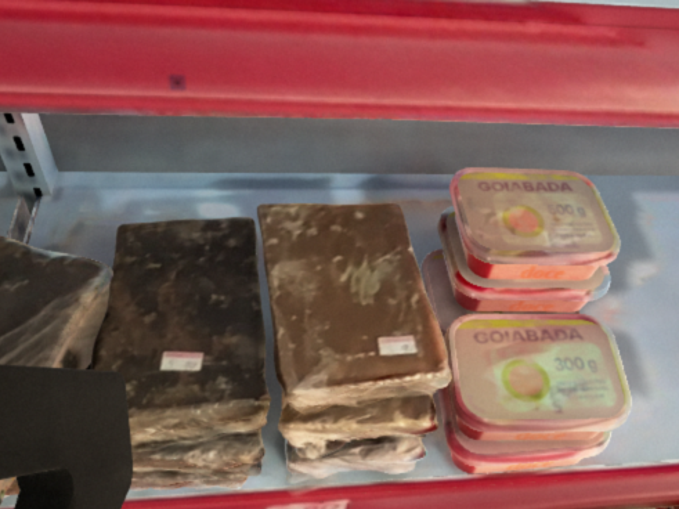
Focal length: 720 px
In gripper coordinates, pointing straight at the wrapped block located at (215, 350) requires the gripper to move down.
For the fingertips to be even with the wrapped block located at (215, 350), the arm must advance 29.4 centimeters.
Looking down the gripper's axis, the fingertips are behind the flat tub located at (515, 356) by 35.8 centimeters.
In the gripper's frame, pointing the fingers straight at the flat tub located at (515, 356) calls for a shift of 5.3 centimeters to the right and 11.2 centimeters down.
